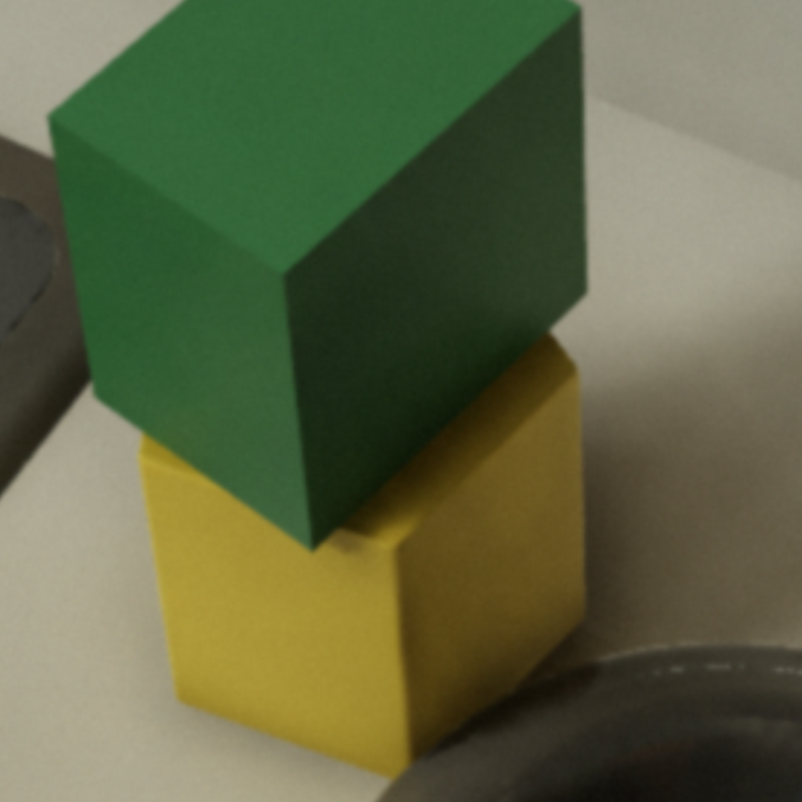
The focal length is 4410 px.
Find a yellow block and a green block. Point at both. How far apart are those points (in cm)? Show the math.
Yellow block: at (361, 661), depth ≈ 39.9 cm
Green block: at (292, 242), depth ≈ 35.3 cm
Gap in the image plane ≈ 3.7 cm
Depth gap = 39.9 - 35.3 = 4.6 cm
Distance = √(gap in the image plane² + depth gap²) = √(3.7² + 4.6²) = 5.9 cm
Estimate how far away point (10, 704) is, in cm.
42.2
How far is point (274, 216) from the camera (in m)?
0.355
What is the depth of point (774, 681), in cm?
41.2
